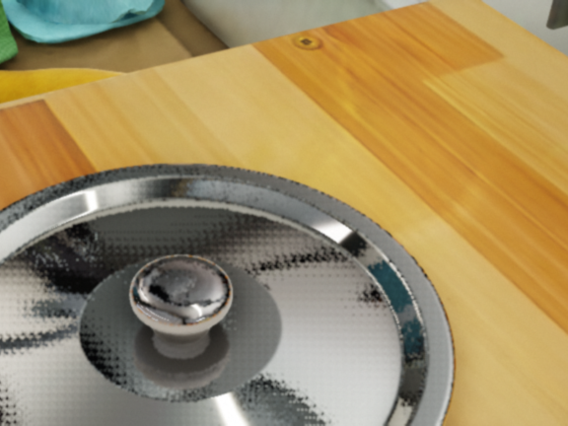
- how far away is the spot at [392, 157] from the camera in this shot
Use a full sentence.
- The estimated depth of the spot at [392, 157] from the camera is 22.9 cm.
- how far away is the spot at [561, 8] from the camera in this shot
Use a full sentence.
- The estimated depth of the spot at [561, 8] from the camera is 43.9 cm.
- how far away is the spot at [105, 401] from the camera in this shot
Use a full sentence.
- The estimated depth of the spot at [105, 401] from the camera is 16.3 cm.
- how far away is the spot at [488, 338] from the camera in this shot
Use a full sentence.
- The estimated depth of the spot at [488, 338] from the camera is 18.5 cm.
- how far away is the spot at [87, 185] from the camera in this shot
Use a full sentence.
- The estimated depth of the spot at [87, 185] from the camera is 20.7 cm.
